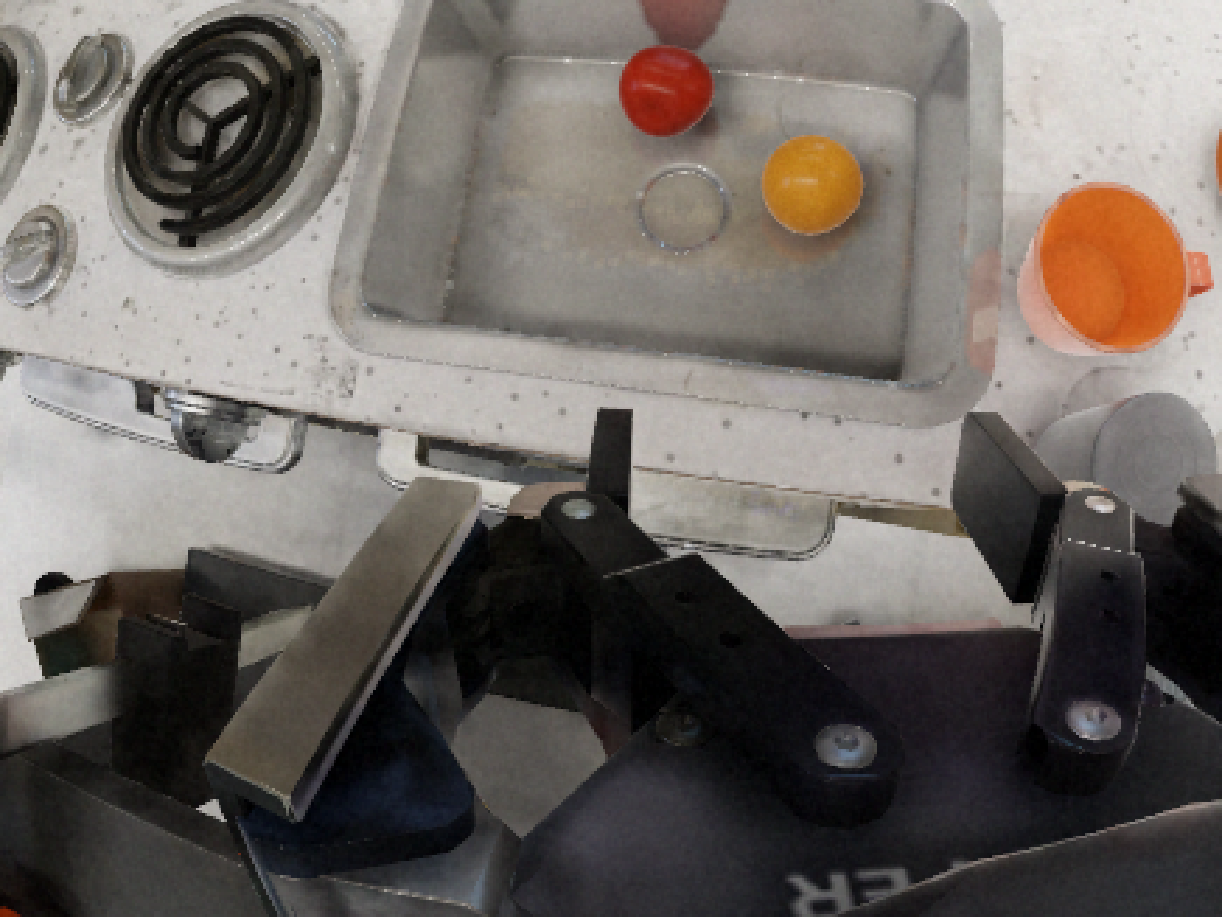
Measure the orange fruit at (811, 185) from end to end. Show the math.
Actual span ≈ 4.1 cm
Opposite edges: (776, 150), (846, 220)
Span in the image = √((846 - 776)² + (220 - 150)²) = 99 px
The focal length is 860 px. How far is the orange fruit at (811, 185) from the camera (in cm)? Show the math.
Distance from the camera = focal length × actual span / span in the image = 860 × 4.1 / 99 = 35.6 cm
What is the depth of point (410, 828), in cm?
6.6
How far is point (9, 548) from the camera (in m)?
0.930
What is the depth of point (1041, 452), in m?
0.270
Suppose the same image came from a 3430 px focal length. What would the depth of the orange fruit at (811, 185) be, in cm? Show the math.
Distance from the camera = focal length × actual span / span in the image = 3430 × 4.1 / 99 = 142.1 cm
